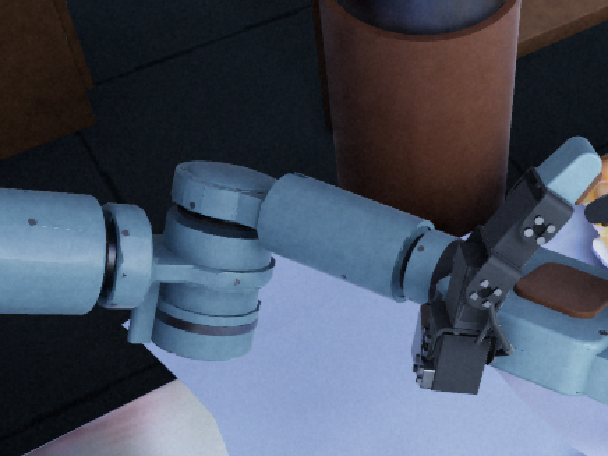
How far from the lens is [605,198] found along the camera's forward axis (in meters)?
0.513

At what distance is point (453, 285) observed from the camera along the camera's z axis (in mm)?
481

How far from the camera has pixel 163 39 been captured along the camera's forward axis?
208.9cm

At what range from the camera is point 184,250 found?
24.65 inches

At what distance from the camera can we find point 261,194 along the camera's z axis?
0.617 m

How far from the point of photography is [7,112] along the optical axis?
1.858 m

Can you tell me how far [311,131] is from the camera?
1908 mm

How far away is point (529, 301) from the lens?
0.514m
